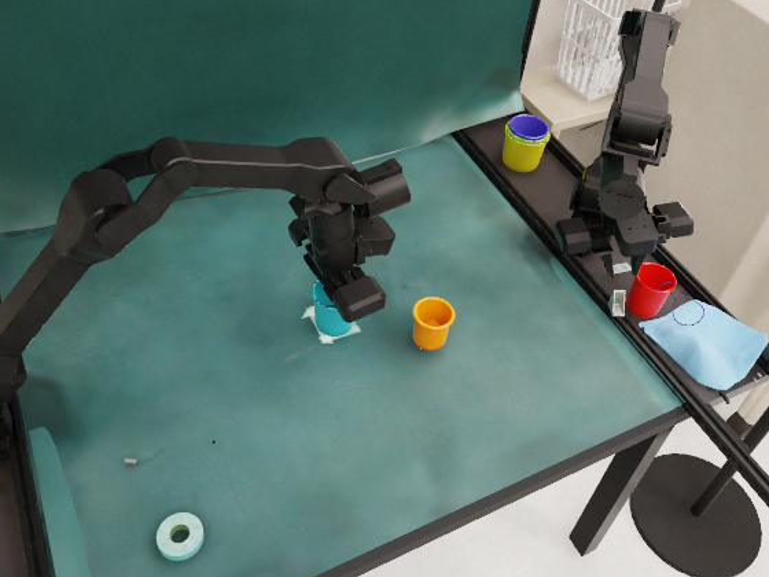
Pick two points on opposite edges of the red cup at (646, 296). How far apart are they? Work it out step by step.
True size ≈ 8.8 cm
Edge pixels: (636, 315), (663, 266)
Size in pixels = √((663 − 636)² + (315 − 266)²) = 56 px
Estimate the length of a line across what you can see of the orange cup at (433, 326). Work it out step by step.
True size ≈ 7.6 cm
Edge pixels: (433, 297), (433, 349)
Size in pixels = 349 − 297 = 52 px
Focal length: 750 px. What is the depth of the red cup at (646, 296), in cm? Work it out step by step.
Distance from the camera = focal length × true size ÷ size in pixels = 750 × 8.8 ÷ 56 = 117.9 cm
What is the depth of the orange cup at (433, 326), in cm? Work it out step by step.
Distance from the camera = focal length × true size ÷ size in pixels = 750 × 7.6 ÷ 52 = 109.6 cm
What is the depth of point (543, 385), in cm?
107.2
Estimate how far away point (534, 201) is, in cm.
136.6
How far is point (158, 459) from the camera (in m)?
0.932
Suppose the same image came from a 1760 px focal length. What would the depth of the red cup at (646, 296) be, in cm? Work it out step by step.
Distance from the camera = focal length × true size ÷ size in pixels = 1760 × 8.8 ÷ 56 = 276.6 cm
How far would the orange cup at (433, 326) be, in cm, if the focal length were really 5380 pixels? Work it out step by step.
Distance from the camera = focal length × true size ÷ size in pixels = 5380 × 7.6 ÷ 52 = 786.3 cm
